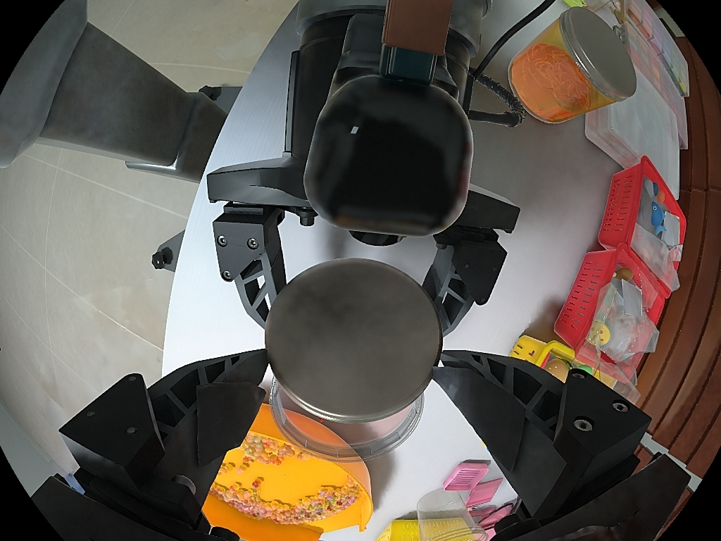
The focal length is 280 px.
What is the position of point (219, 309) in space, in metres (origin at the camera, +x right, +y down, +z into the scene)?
(-0.126, 0.035, 0.223)

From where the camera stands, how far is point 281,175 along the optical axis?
101mm

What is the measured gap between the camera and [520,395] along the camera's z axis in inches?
3.05

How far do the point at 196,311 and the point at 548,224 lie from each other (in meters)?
0.34

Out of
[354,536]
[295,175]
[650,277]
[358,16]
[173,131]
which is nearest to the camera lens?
[358,16]

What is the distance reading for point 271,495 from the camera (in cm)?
26.8

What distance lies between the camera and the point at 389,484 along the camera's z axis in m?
0.27

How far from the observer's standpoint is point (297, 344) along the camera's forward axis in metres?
0.12

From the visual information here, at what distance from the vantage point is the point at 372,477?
0.27 m

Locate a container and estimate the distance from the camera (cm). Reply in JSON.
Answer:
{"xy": [628, 332], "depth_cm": 17.7}

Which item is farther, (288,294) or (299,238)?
(299,238)

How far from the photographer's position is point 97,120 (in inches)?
5.25

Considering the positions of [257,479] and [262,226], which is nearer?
[262,226]

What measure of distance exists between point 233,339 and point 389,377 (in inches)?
6.93

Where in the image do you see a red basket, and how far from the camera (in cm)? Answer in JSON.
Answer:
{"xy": [607, 237], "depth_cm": 20.7}

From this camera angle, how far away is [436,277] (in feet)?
0.47

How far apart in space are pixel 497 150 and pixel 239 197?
214 mm

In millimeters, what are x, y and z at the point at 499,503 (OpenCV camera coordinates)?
(232, 388, 303)

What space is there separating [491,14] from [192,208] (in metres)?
0.36
